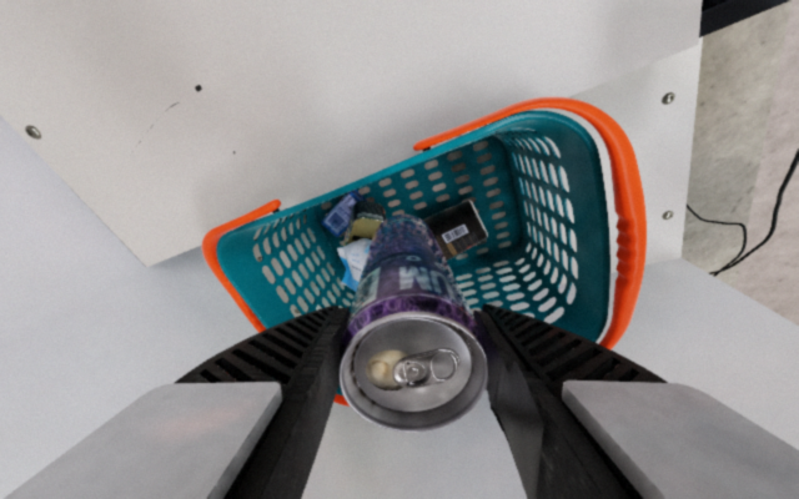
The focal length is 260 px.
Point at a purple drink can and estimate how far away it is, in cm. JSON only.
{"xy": [405, 334], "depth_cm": 8.8}
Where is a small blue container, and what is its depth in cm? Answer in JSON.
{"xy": [340, 216], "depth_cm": 41.0}
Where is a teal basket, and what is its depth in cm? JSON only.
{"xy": [229, 251], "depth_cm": 26.6}
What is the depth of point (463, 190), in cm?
39.1
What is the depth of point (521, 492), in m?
0.246
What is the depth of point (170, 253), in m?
0.326
